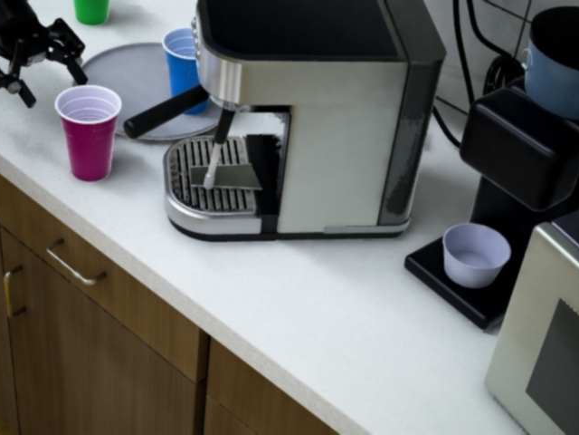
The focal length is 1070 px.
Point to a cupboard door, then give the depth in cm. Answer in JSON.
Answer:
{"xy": [111, 377], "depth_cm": 170.2}

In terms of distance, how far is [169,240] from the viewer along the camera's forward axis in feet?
4.773

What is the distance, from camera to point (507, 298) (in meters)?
1.398

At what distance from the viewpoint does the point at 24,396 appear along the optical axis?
1990 mm

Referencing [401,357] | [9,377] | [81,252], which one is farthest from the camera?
[9,377]

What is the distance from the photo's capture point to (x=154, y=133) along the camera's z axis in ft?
5.319

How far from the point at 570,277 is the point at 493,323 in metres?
0.288

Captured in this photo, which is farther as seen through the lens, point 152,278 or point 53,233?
point 53,233

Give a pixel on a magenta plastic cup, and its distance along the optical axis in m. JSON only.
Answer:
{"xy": [90, 157], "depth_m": 1.496}

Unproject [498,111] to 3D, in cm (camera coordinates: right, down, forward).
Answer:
(25.2, -12.7, 130.0)

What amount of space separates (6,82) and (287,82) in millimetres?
421

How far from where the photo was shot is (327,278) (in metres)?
1.429

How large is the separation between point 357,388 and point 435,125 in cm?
58.1

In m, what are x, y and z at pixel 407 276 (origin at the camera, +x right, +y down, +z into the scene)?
(0.159, 0.080, 1.447)

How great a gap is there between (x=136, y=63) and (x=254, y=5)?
44.6 centimetres

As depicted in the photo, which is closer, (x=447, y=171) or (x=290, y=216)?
(x=290, y=216)

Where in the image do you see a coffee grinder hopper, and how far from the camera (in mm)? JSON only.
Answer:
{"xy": [574, 27], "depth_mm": 1301}

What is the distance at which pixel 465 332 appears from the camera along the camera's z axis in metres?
1.379

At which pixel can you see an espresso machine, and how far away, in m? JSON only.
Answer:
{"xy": [355, 84], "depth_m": 1.320}

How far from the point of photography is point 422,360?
1.334 meters

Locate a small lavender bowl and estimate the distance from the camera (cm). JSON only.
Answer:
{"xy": [469, 242], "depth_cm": 144.3}

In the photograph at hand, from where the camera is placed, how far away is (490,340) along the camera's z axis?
137.2 cm
